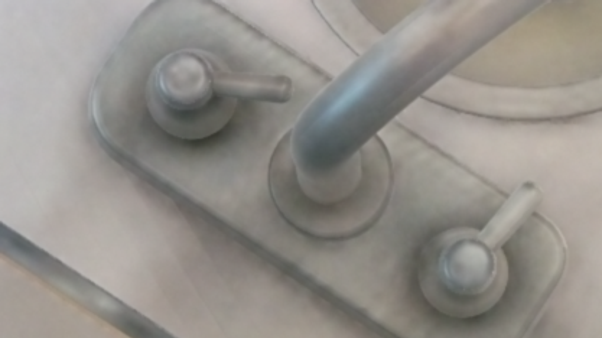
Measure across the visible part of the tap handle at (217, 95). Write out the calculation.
Physical span ≈ 2.3 cm
Edges: (205, 136), (226, 66)
Span in the image = √((226 − 205)² + (136 − 66)²) = 73 px
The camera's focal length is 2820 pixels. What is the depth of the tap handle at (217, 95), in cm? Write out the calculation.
Distance = focal length × physical span / span in the image = 2820 × 2.3 / 73 = 88.8 cm
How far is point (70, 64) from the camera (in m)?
0.890
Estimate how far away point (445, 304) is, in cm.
86.1
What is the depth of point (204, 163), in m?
0.878
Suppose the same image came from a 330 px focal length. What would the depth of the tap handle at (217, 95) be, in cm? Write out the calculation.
Distance = focal length × physical span / span in the image = 330 × 2.3 / 73 = 10.4 cm
